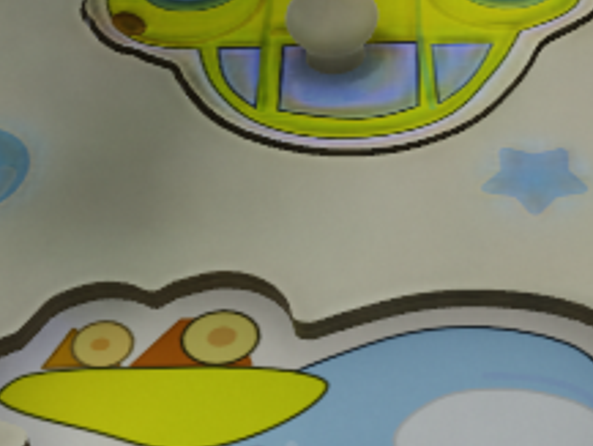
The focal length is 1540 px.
By what amount is the point at (x=181, y=6) deeper than the point at (x=277, y=244)?
A: 1.6 inches B: 2.8 inches C: 0.9 inches
=> A
So is the point at (x=285, y=321) further from the camera than 15 inches, would you say?
A: Yes B: No
=> B
Find the distance between the point at (x=310, y=146) and the camera.
A: 35.2 inches B: 8.2 inches C: 4.0 inches D: 17.0 inches
=> B
How far apart, point to point, are the point at (x=310, y=146) and the point at (x=465, y=212)?
=> 1.0 inches
Give the depth of the point at (x=465, y=212) relative to the camera.
A: 1.9 inches B: 15.5 inches C: 7.7 inches D: 3.9 inches
=> C
How far is the point at (x=277, y=244) away from the point at (x=72, y=176)?
A: 5.5 inches B: 2.6 inches C: 1.3 inches D: 11.5 inches
=> C
